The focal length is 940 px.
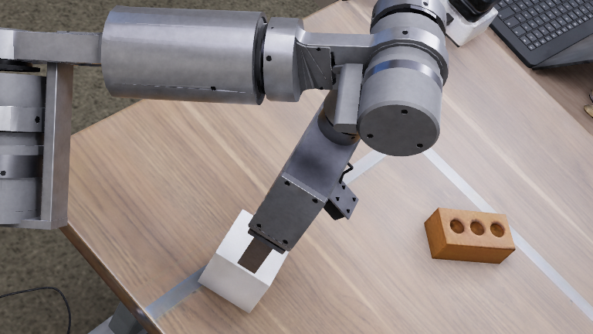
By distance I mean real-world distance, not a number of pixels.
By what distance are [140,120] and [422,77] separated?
522mm

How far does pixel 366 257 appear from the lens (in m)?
1.100

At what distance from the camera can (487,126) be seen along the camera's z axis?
1.307 meters

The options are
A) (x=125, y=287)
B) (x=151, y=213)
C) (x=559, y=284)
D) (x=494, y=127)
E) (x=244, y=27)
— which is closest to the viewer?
(x=244, y=27)

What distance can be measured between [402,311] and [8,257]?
3.506 ft

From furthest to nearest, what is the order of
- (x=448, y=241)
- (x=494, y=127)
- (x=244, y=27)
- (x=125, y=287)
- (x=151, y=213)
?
(x=494, y=127) > (x=448, y=241) > (x=151, y=213) > (x=125, y=287) > (x=244, y=27)

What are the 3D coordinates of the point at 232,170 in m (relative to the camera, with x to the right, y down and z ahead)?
(-0.075, 0.004, 1.099)

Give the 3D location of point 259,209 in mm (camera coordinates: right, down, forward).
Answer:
(-31, 36, 796)

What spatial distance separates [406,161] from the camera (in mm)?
1211

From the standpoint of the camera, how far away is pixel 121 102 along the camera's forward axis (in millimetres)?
2206

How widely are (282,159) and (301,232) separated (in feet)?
1.143

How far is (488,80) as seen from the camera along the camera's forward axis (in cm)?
136.5

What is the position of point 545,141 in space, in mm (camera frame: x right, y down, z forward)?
(354, -36, 1335)

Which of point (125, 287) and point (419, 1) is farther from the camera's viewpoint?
point (125, 287)

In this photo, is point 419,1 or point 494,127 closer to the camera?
point 419,1

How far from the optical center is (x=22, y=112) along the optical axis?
702 mm

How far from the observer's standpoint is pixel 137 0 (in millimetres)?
2408

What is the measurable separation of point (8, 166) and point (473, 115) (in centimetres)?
76.7

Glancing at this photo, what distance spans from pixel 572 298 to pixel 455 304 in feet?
0.579

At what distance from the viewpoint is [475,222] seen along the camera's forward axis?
1145 mm

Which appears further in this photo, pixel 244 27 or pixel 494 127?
pixel 494 127

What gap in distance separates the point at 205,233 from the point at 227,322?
10.8cm

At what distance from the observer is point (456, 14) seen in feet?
4.444
